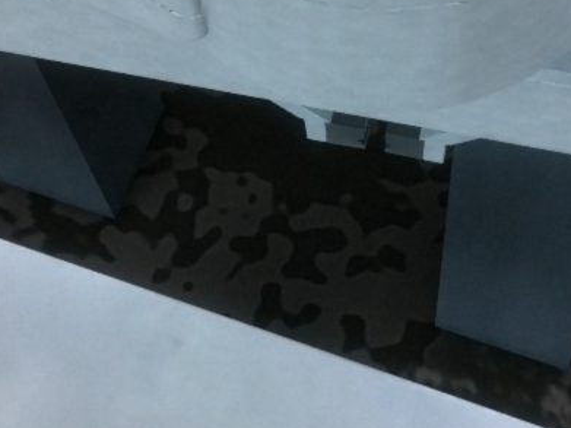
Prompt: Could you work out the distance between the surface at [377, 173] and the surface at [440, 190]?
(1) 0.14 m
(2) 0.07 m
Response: (2)

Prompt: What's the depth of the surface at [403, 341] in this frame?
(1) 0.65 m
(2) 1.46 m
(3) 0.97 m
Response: (2)

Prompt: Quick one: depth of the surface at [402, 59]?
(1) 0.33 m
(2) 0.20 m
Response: (2)

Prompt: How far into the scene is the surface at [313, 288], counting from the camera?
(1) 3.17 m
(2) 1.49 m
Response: (2)

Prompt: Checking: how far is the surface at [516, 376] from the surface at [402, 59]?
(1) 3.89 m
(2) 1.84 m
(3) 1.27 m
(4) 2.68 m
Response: (3)

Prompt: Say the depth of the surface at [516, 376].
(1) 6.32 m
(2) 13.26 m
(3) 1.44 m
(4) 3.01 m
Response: (3)

